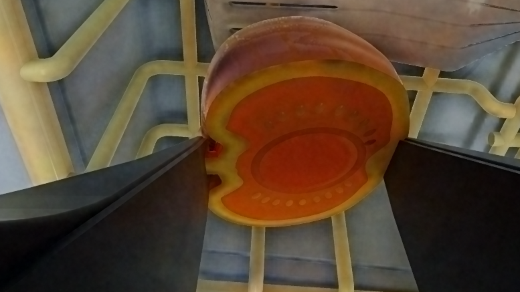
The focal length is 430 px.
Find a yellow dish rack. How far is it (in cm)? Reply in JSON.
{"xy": [30, 118], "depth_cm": 8.5}
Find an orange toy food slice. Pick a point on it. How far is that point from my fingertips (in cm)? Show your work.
Where the fingertips would meet: at (293, 151), depth ≈ 10.4 cm
Orange toy food slice: at (319, 112), depth ≈ 8.5 cm
Forward = object depth − fingertip depth = 8.5 − 10.4 = -1.9 cm
Right of the fingertips ≈ 0.3 cm
Down from the fingertips ≈ -0.9 cm
Straight-line distance = √(forward² + right² + down²) = √((-1.9)² + 0.3² + (-0.9)²) = 2.1 cm
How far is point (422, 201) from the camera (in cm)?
8.3
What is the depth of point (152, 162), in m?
0.060
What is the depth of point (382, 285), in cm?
12.7
